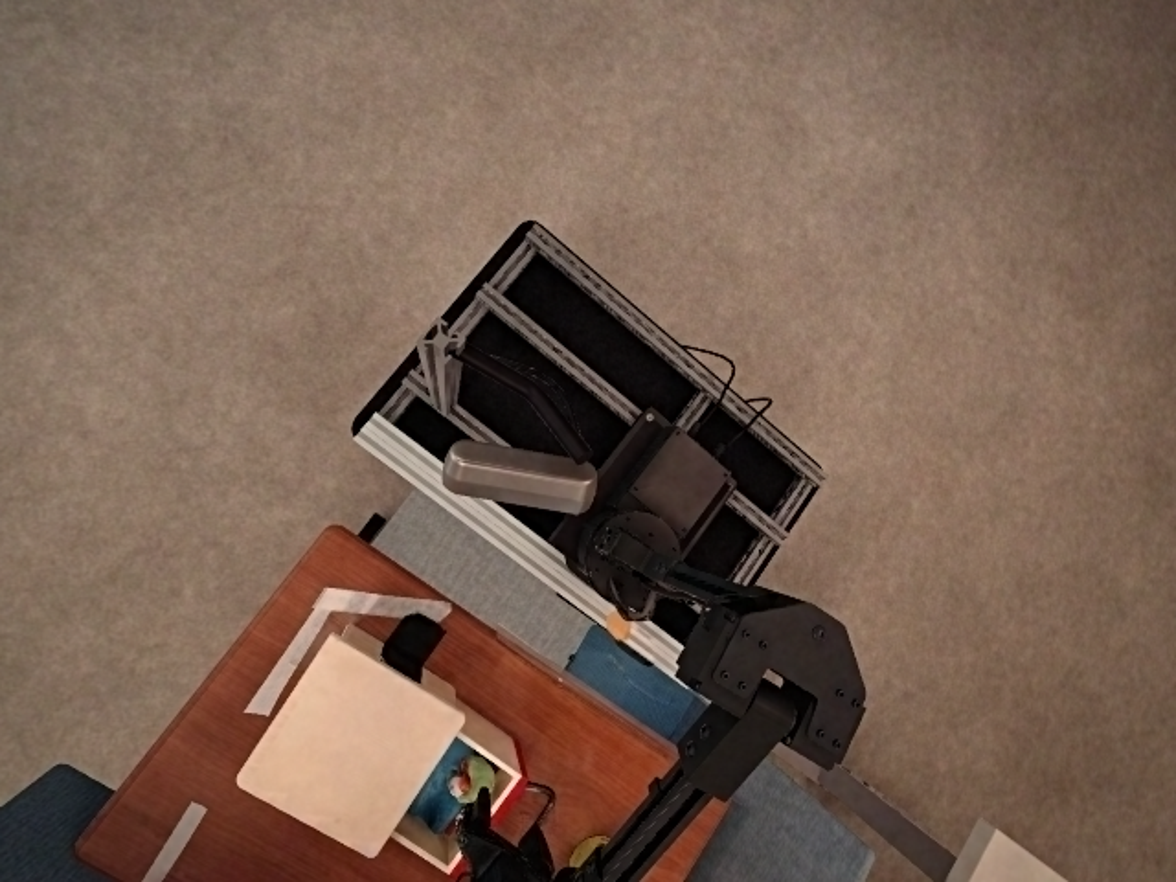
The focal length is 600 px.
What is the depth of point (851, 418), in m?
1.56
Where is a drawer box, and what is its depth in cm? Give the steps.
Position in the image: (359, 713)
Opposite edges: (300, 679), (433, 767)
Span in the image = √((433 - 300)² + (767 - 679)²) = 159 px
True span ≈ 14.9 cm
Distance from the camera = focal length × true span / span in the image = 600 × 14.9 / 159 = 56.2 cm
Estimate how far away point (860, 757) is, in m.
1.53
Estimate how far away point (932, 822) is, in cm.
156.8
